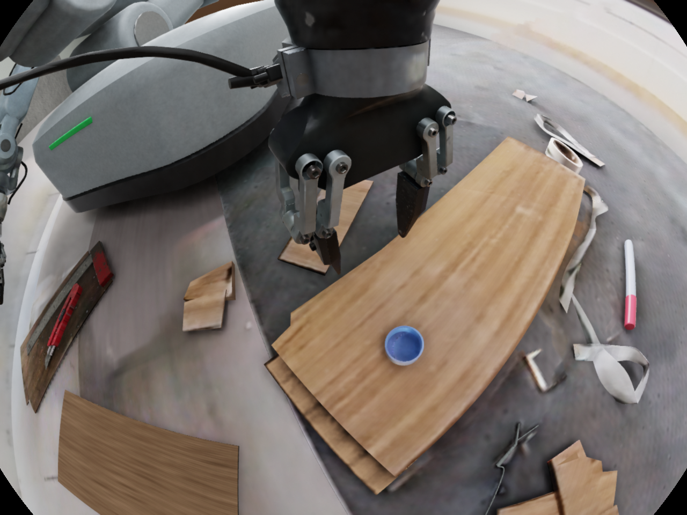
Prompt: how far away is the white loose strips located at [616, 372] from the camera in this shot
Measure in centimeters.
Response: 17.0 centimeters

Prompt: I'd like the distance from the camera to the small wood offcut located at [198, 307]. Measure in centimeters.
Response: 28.1 centimeters

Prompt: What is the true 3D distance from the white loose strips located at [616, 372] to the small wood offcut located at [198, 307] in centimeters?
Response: 46.7 centimeters

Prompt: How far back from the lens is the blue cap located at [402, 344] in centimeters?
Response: 21.5 centimeters

